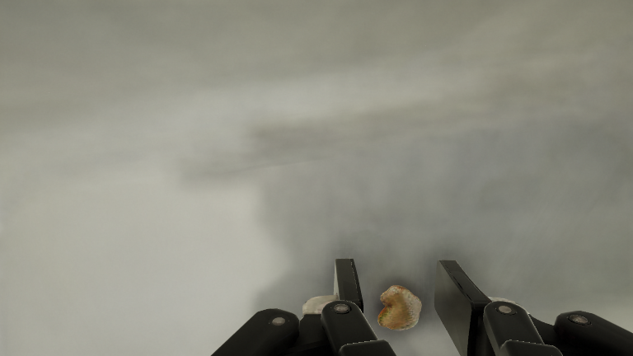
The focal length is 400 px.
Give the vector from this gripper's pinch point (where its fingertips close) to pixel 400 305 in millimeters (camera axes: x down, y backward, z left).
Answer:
(12, -5, -3)

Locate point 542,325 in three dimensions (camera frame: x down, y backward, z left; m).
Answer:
(0.043, -0.118, -0.066)

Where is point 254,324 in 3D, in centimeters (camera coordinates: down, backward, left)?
(4.0, -11.0, 1.7)

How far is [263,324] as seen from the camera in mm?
110

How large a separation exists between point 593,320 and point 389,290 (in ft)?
0.251

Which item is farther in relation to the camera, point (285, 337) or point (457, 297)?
point (457, 297)

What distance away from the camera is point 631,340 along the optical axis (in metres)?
0.101

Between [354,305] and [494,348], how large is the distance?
0.038 metres

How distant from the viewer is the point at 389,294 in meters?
0.171

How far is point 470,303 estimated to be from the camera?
0.126 meters

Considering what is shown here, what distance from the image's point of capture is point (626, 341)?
10.1 cm

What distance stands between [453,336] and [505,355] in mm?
49

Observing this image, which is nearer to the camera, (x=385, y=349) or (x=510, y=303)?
(x=385, y=349)

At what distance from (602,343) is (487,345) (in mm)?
28

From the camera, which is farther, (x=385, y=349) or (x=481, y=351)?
(x=481, y=351)

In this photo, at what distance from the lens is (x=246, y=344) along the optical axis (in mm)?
101

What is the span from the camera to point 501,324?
0.359 feet

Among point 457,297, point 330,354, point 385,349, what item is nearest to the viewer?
point 385,349

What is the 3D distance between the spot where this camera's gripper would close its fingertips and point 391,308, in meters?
0.014

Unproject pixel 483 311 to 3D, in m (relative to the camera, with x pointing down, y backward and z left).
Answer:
(0.041, -0.124, -0.051)

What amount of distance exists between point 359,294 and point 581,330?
6.1 centimetres

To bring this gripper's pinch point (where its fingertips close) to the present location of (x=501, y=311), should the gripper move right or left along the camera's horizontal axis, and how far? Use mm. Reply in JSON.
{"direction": "right", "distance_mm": 22}

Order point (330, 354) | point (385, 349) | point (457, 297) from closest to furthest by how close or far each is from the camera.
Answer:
point (385, 349), point (330, 354), point (457, 297)

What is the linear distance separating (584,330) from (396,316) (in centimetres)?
7.4

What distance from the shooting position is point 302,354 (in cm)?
10.8

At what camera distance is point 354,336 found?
102 mm
